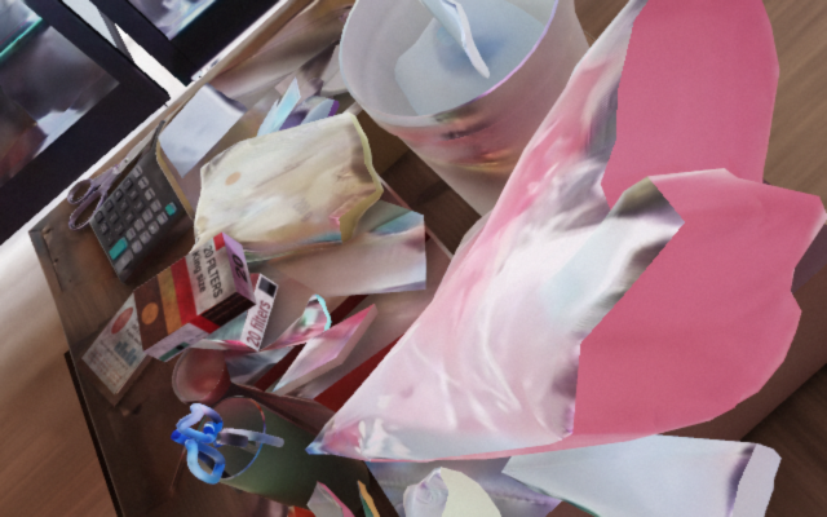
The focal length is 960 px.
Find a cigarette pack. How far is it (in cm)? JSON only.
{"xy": [181, 287], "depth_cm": 71.0}
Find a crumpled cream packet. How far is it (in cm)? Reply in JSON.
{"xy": [259, 176], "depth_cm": 76.7}
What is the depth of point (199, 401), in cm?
75.3
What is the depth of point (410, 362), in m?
0.550
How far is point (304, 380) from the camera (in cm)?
68.3
